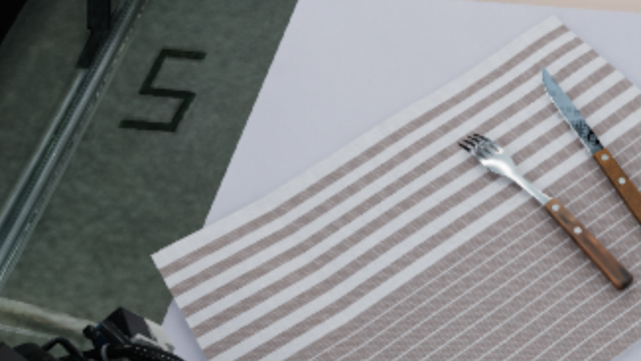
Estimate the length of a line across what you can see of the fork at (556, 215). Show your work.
True span ≈ 19.5 cm
Opposite edges: (469, 136), (631, 283)
Span in the image = sqrt((631 - 469)^2 + (283 - 136)^2) = 219 px
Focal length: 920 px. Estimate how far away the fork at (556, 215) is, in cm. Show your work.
Depth = focal length * true span / span in the image = 920 * 19.5 / 219 = 81.9 cm
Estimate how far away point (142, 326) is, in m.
0.630
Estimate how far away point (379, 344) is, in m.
0.737
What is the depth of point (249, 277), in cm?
78.4
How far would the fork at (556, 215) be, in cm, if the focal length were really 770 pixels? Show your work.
Depth = focal length * true span / span in the image = 770 * 19.5 / 219 = 68.6 cm
